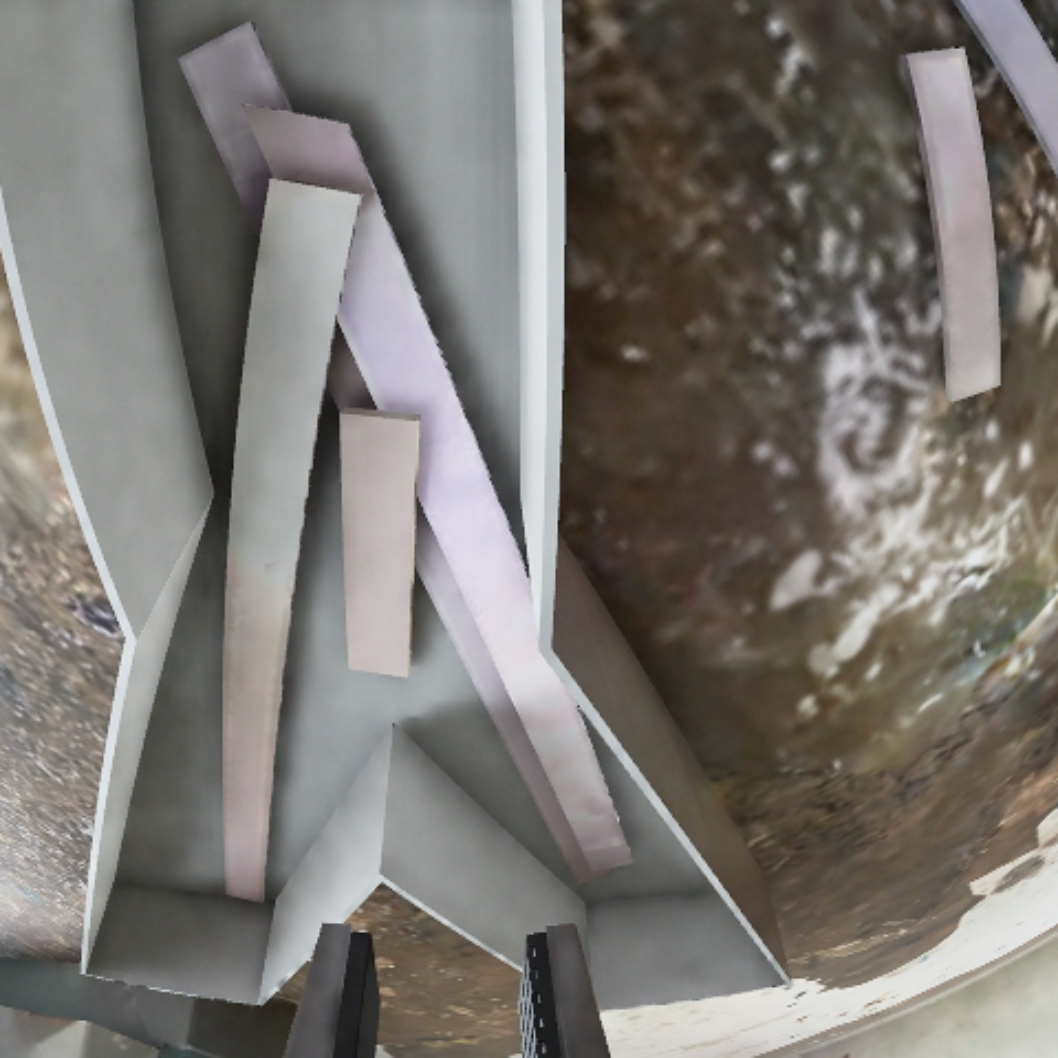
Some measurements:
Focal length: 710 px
* **the offcut @ [366, 448] width across:** 1.6 centimeters
* **the long strip @ [272, 446] z-depth:** 13.6 centimeters
* **3D distance between the short strip @ [951, 179] and the long strip @ [272, 446]:** 15.1 centimeters
* **lens-to-offcut @ [366, 448] distance:** 13.6 centimeters
